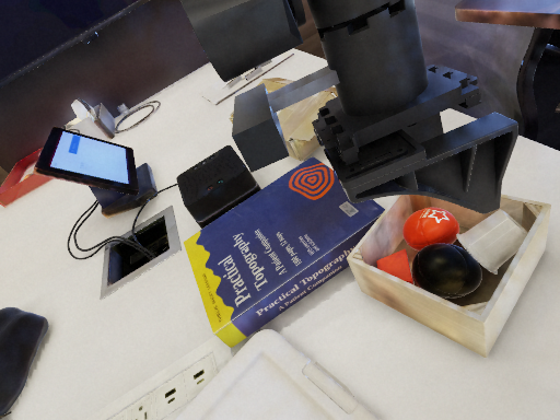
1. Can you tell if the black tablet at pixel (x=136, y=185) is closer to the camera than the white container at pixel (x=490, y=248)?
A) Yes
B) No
B
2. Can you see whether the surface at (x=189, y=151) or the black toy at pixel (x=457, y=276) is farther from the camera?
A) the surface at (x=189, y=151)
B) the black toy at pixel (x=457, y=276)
A
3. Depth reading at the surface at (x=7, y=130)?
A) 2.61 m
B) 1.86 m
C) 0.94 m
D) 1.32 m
D
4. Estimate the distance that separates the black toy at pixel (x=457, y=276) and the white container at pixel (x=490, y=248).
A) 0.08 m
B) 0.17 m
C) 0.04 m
C
